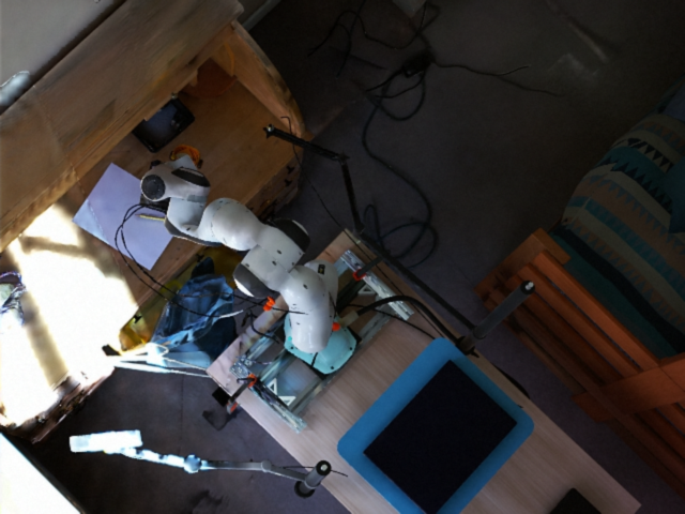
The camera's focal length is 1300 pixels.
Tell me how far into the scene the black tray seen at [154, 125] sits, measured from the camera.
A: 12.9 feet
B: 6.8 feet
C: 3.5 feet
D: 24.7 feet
A

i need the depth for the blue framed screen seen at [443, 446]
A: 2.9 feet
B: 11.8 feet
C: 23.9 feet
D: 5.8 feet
B

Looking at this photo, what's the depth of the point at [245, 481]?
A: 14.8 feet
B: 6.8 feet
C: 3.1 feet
A

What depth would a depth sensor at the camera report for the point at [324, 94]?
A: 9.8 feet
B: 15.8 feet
B

